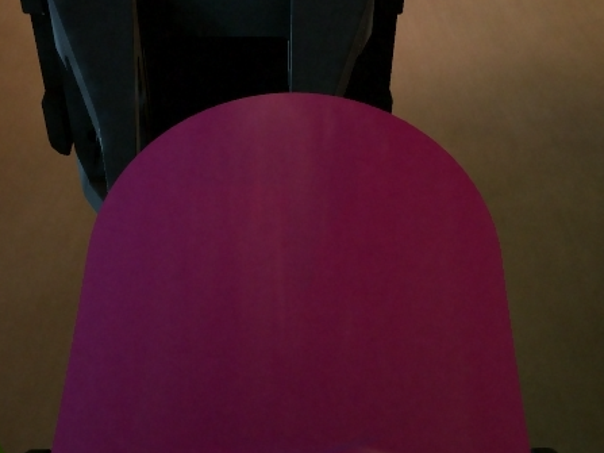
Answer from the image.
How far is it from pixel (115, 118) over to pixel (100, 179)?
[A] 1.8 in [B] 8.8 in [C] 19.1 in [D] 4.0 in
A
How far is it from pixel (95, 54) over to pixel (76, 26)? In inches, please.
0.4 in.
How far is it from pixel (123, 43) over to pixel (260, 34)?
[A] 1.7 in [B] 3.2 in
A
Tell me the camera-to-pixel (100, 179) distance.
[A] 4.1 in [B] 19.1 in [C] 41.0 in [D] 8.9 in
D
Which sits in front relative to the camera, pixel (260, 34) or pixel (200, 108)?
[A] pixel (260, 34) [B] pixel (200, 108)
A
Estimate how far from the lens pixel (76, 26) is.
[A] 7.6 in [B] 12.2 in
A
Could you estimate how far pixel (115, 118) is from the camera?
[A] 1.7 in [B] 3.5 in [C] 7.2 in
C
